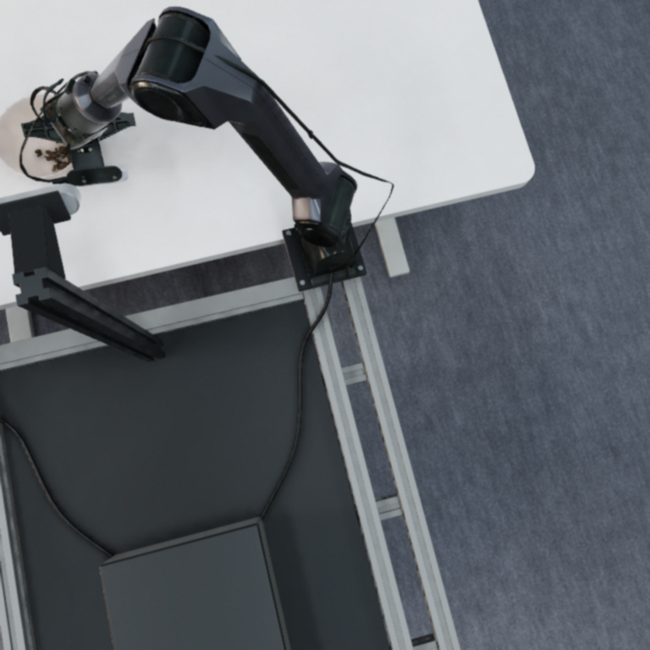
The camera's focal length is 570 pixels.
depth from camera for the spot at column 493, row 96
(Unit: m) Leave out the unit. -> 1.067
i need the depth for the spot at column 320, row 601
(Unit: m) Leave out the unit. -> 0.865
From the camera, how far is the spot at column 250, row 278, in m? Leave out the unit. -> 1.755
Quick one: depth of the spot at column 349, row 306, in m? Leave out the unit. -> 0.933
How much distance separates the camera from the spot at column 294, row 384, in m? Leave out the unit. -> 0.923
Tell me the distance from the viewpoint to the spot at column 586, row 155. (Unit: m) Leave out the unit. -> 1.876
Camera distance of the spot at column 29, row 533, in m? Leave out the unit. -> 0.866
